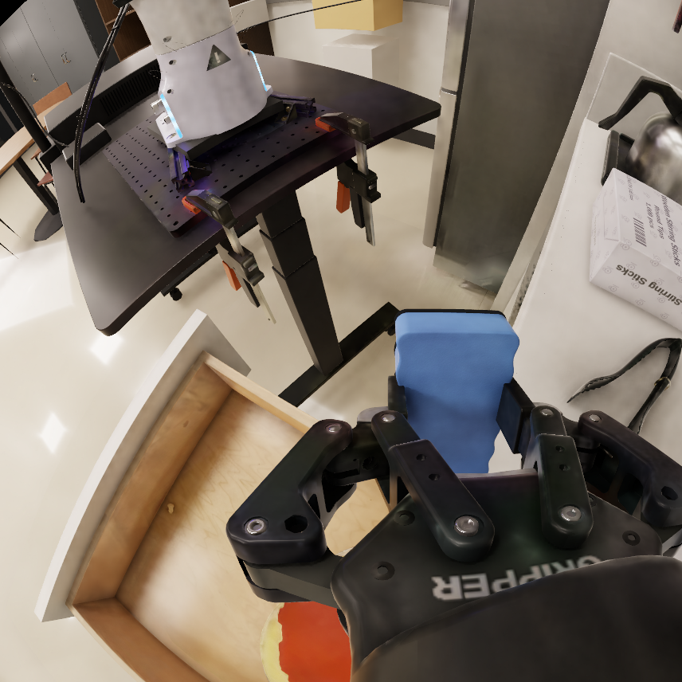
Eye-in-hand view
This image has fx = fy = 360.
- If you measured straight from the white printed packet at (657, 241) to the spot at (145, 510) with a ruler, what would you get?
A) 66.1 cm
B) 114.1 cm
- A) 66.1 cm
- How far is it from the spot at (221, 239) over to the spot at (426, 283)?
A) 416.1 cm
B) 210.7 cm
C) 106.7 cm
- C) 106.7 cm
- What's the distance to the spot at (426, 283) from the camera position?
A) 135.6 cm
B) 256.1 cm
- A) 135.6 cm
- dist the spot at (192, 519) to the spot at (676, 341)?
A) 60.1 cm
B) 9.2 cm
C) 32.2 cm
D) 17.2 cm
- A) 60.1 cm
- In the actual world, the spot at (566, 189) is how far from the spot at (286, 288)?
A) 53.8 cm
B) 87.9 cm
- A) 53.8 cm
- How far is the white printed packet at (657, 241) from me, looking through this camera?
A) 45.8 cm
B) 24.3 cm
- B) 24.3 cm
